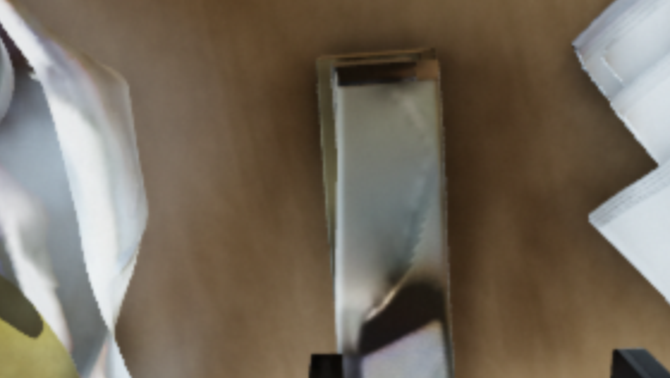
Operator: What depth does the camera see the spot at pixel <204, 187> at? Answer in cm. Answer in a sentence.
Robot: The z-distance from the camera to the spot at pixel <204, 187> is 25.0 cm.
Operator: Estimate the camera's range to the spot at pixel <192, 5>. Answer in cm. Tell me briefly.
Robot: The spot at pixel <192, 5> sits 23.7 cm from the camera.
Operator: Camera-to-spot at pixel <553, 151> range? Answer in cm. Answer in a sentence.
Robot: Measured from the camera, the spot at pixel <553, 151> is 24.7 cm away.
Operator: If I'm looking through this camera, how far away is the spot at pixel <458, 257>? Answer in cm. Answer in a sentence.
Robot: The camera's distance to the spot at pixel <458, 257> comes out to 25.5 cm.
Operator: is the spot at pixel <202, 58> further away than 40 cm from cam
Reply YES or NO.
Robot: NO
